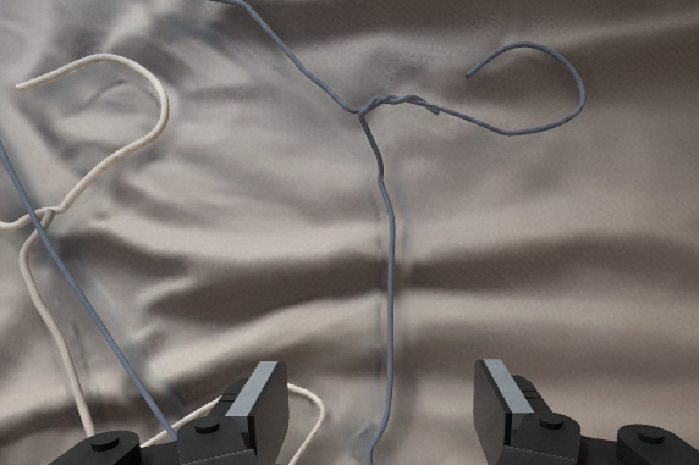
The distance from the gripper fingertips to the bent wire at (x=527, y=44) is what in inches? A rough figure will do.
7 in.

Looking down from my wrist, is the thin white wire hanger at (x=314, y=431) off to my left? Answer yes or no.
Yes.

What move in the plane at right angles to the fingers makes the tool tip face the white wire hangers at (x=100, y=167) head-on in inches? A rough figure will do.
Left: 5 in, up: 3 in.

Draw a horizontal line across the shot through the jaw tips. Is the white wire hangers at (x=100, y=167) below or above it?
Above.

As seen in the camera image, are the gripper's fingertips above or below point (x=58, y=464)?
Above.

